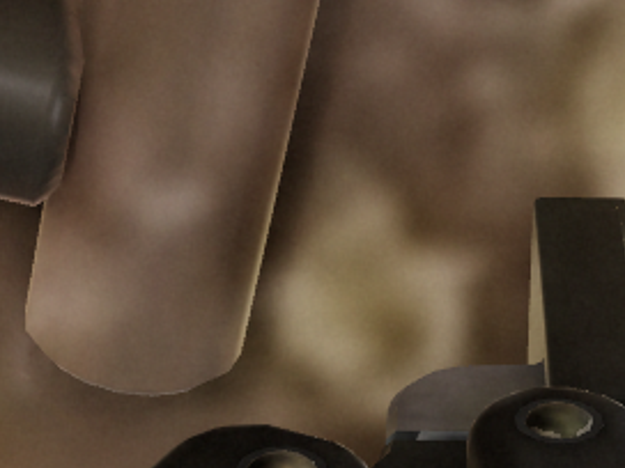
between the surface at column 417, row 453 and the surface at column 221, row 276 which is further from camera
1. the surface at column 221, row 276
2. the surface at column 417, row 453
1. the surface at column 221, row 276
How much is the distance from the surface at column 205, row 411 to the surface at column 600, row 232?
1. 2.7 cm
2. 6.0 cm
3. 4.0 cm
2. 6.0 cm
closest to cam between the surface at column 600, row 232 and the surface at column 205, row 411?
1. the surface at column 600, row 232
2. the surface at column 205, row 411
1. the surface at column 600, row 232
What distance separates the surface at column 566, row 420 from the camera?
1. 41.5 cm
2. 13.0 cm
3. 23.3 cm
2. 13.0 cm
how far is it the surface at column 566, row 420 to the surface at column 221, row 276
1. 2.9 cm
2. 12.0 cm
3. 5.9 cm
3. 5.9 cm
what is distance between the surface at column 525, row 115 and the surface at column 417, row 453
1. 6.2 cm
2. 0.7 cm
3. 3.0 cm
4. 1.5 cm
1. 6.2 cm
